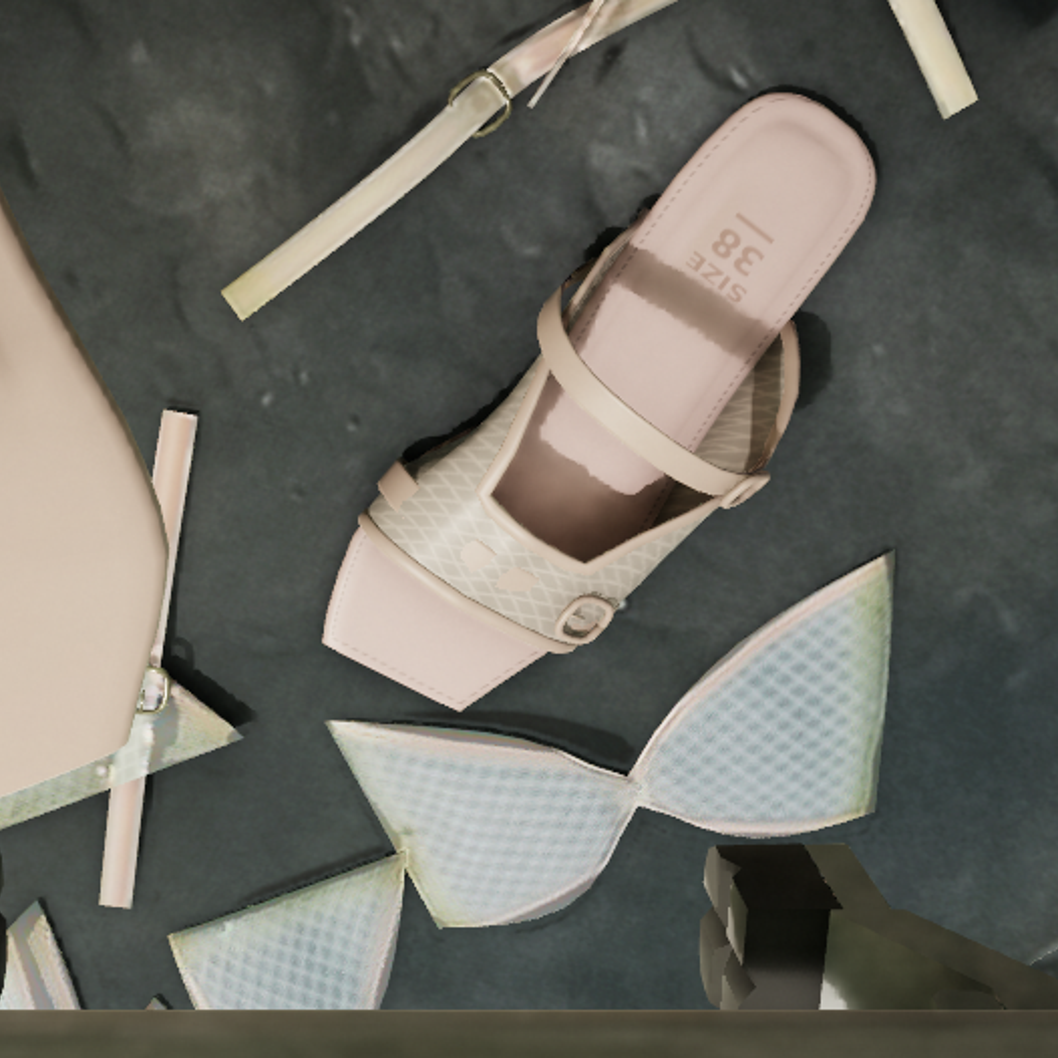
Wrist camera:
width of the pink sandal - 85 mm.
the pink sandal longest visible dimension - 247 mm.
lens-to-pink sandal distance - 567 mm.
